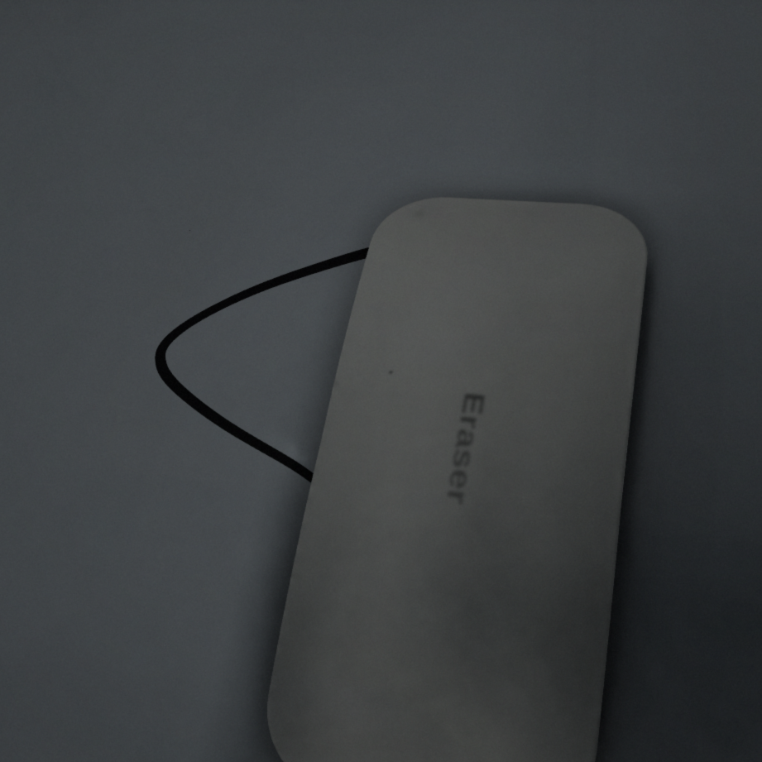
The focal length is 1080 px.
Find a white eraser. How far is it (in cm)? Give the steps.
Location: (440, 572)
Edges: (311, 484), (620, 515)
Apparent size = sqrt((620 - 311)^2 + (515 - 484)^2) = 311 px
Actual size: about 5.9 cm
Distance from the camera = focal length * actual size / apparent size = 1080 * 5.9 / 311 = 20.5 cm
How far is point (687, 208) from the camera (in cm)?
25.6
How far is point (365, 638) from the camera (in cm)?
19.7
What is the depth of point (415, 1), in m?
0.30
